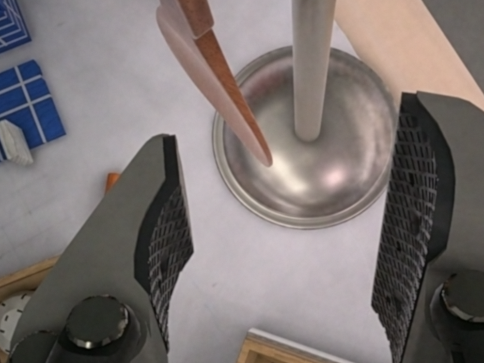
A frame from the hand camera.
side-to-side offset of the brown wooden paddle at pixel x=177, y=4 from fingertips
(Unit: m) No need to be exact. About 0.03 m left.
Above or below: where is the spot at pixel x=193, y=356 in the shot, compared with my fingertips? The spot at pixel x=193, y=356 appears below the fingertips in the shot.
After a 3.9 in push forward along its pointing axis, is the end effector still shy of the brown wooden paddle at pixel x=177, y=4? no
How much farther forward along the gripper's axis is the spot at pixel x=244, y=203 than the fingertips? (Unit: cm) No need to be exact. 22 cm or so.
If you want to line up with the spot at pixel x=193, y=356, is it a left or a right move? The spot at pixel x=193, y=356? left.
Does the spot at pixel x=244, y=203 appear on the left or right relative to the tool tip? Easy: left.
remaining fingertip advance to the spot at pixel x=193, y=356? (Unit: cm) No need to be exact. Roughly 12 cm ahead of the tips.
